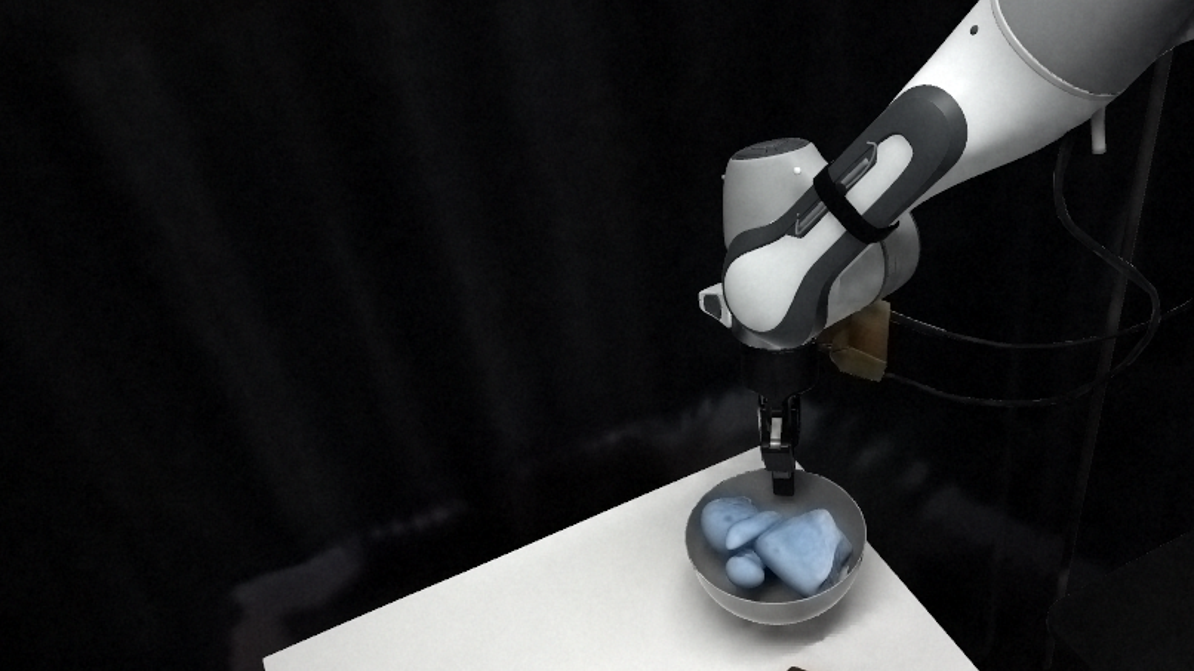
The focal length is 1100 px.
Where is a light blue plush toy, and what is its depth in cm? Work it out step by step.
Location: (800, 557)
Opposite edges: (703, 536), (848, 558)
Span in the image = √((848 - 703)² + (558 - 536)²) = 147 px
Physical span ≈ 13.7 cm
Distance from the camera = focal length · physical span / span in the image = 1100 · 13.7 / 147 = 102.5 cm
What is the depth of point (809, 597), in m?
0.97
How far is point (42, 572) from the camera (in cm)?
120.2
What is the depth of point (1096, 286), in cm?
167.8
